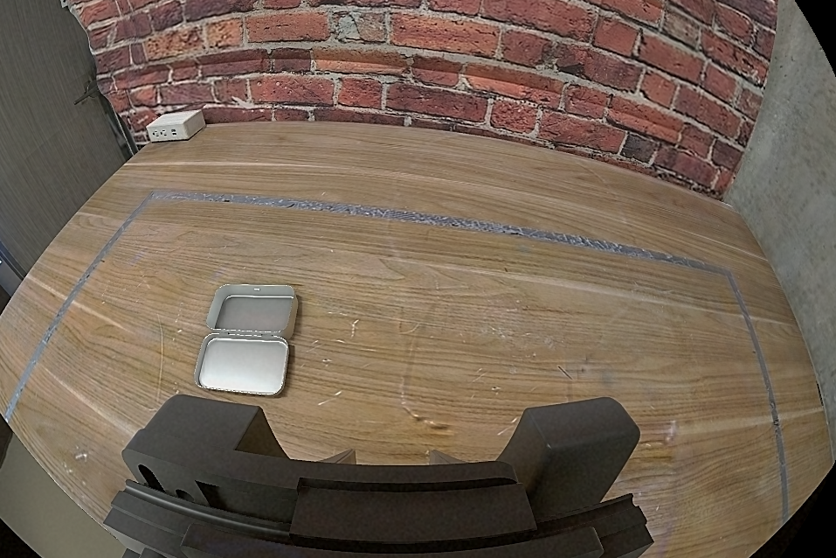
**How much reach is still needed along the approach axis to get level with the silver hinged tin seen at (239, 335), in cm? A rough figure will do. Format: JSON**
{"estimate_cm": 16}

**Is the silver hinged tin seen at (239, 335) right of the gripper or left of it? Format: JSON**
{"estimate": "left"}

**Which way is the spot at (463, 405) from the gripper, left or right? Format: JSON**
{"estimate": "right"}

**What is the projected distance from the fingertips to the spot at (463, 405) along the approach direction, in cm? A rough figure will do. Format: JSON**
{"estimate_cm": 12}

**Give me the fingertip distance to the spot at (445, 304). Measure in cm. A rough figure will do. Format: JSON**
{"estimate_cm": 22}

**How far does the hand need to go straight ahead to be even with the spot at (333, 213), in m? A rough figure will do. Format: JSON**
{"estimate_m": 0.33}

